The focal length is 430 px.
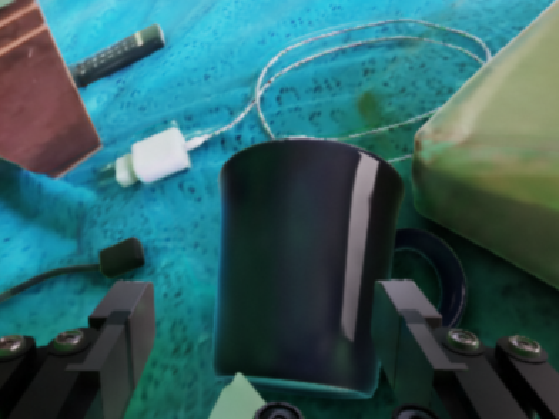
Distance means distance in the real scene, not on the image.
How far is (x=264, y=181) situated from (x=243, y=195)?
0.013m

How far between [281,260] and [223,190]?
58 millimetres

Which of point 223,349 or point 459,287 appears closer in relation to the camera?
point 223,349

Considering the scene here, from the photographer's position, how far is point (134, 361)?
3.53 inches

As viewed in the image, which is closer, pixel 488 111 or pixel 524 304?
pixel 488 111

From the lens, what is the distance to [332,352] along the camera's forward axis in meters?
0.164

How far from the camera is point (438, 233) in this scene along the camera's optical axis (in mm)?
253

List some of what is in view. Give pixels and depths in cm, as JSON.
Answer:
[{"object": "white charging cable", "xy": [197, 140], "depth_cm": 34.5}, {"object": "white charger plug", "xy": [163, 148], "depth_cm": 33.6}, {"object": "black cord", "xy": [131, 247], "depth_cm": 29.5}, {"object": "dark mug", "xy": [340, 195], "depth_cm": 18.6}, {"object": "black remote control", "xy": [84, 70], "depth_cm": 47.3}, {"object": "flower planter", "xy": [19, 93], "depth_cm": 32.0}]

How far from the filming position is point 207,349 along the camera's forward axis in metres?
0.249

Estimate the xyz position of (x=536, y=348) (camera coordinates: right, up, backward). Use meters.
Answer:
(0.043, -0.023, -0.075)

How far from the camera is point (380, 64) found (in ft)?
1.172

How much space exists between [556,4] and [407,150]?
11.3 cm

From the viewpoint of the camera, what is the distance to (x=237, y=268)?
0.609 ft

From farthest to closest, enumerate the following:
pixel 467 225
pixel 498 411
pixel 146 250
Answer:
pixel 146 250
pixel 467 225
pixel 498 411

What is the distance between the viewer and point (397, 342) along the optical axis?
9.0 cm

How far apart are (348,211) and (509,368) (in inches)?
4.46

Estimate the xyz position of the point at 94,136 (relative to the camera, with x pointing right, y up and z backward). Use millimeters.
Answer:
(-174, 69, -393)

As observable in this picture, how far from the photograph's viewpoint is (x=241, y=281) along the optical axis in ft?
0.595
